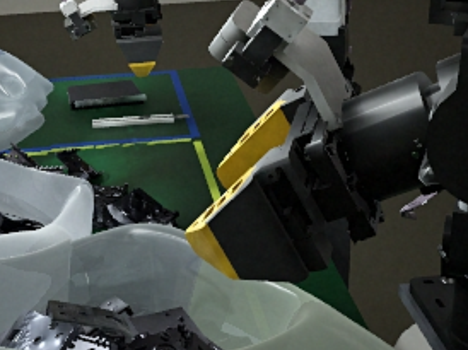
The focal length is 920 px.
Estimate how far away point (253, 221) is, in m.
0.464
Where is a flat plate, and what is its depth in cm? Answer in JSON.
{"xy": [106, 321], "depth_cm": 59.2}
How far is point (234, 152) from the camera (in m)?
0.566
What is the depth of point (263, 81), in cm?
48.9
